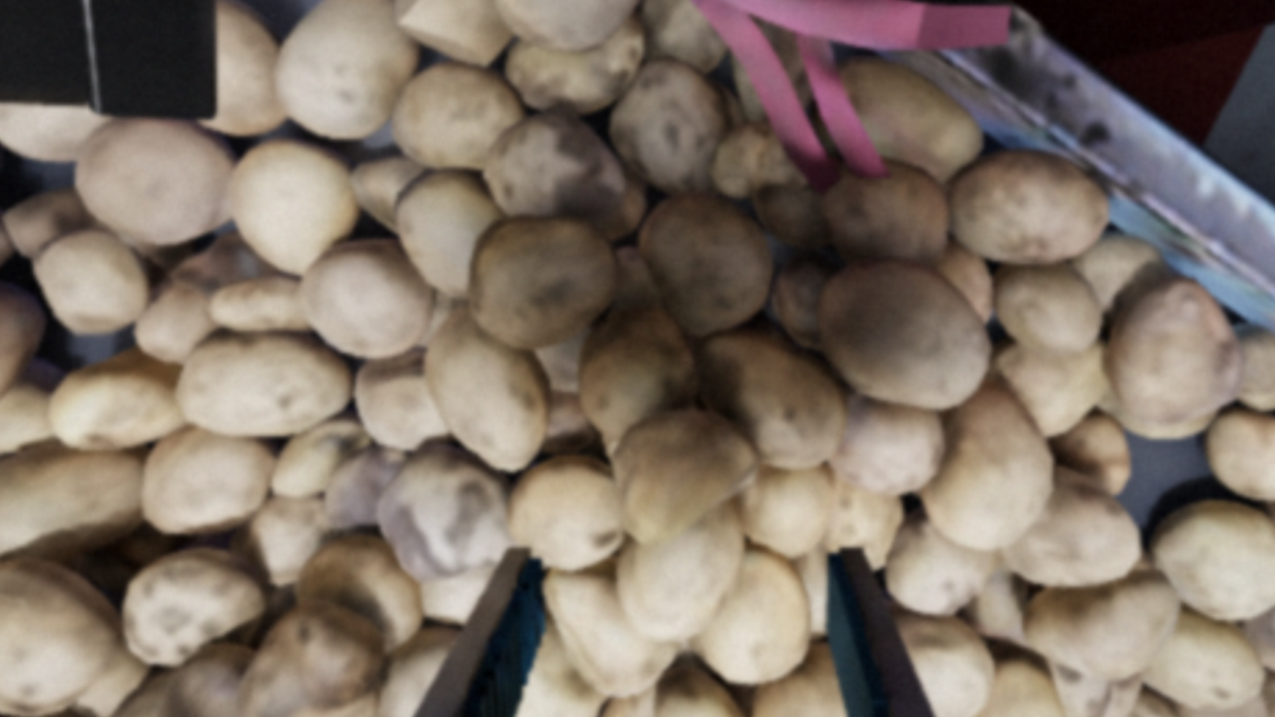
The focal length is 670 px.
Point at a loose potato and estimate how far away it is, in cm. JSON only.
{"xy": [676, 465], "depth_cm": 19.9}
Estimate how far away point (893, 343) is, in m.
0.21
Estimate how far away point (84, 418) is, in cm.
23.5
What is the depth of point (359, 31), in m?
0.23
